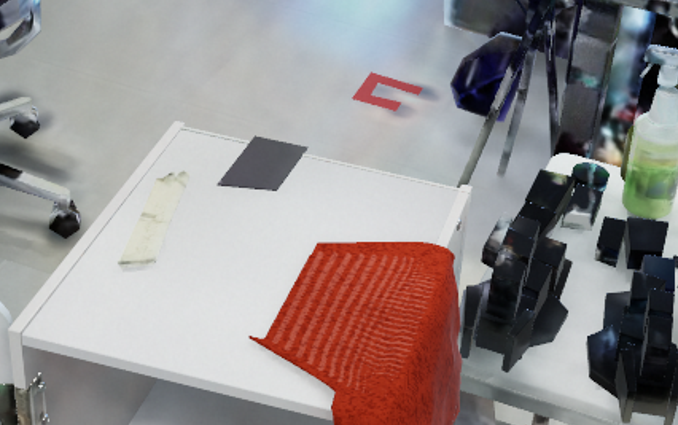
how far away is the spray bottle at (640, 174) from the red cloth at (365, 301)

Approx. 1301 millimeters.

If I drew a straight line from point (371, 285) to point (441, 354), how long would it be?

Approx. 73 millimeters.

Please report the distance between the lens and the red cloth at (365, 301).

Approx. 1006 millimeters.

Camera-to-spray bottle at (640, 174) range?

Approx. 2217 millimeters.

